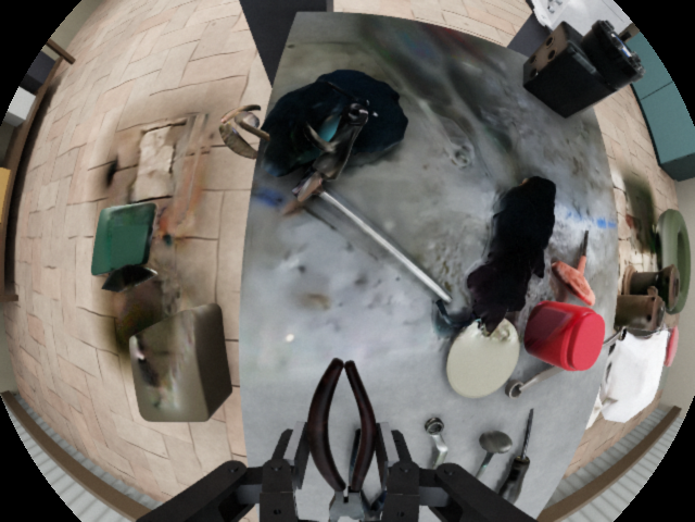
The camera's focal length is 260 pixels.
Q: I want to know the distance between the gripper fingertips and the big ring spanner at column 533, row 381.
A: around 21.7 cm
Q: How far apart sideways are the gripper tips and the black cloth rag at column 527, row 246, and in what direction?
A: right 17.7 cm
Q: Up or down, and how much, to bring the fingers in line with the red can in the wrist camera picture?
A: up 3.9 cm
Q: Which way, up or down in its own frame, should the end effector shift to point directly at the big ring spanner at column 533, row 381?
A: down
